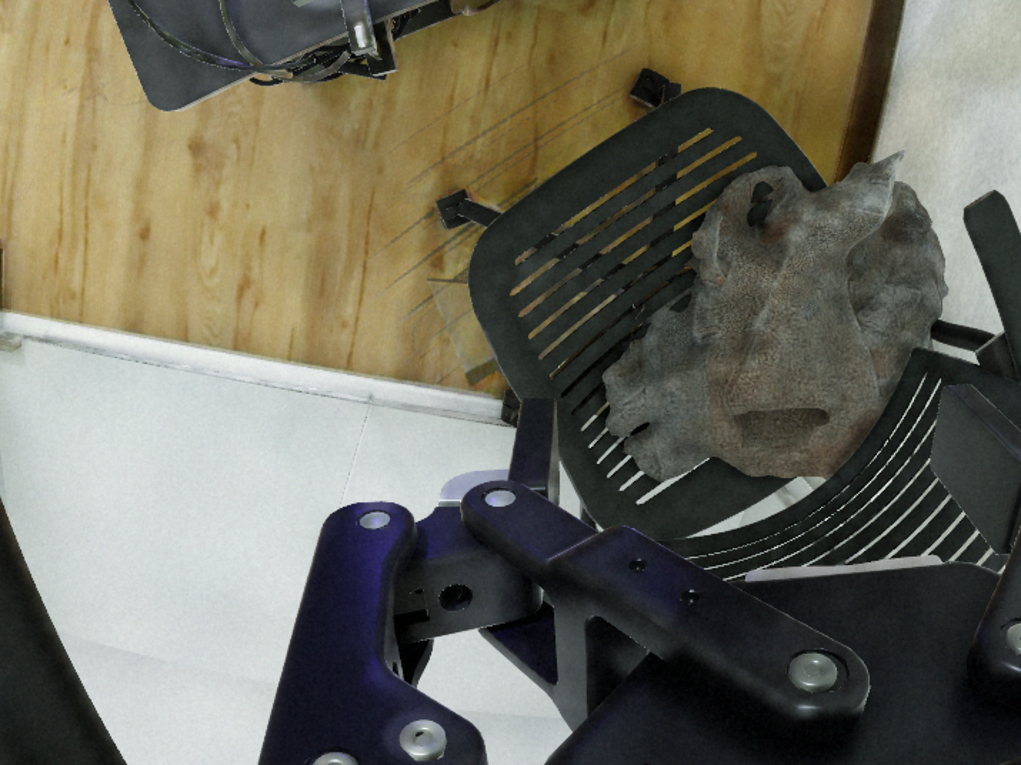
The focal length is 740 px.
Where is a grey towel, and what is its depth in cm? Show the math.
Pixel: (651, 363)
Edges: (638, 467), (771, 165)
Span in pixels = √((771 − 638)² + (467 − 165)²) = 330 px
True span ≈ 37.9 cm
Depth = focal length × true span ÷ span in pixels = 740 × 37.9 ÷ 330 = 85.0 cm
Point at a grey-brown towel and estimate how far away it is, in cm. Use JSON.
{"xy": [801, 388], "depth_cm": 76.2}
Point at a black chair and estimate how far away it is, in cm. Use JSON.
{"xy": [710, 495], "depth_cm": 90.3}
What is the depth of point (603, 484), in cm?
87.5
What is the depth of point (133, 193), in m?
1.134
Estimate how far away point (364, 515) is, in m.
0.108
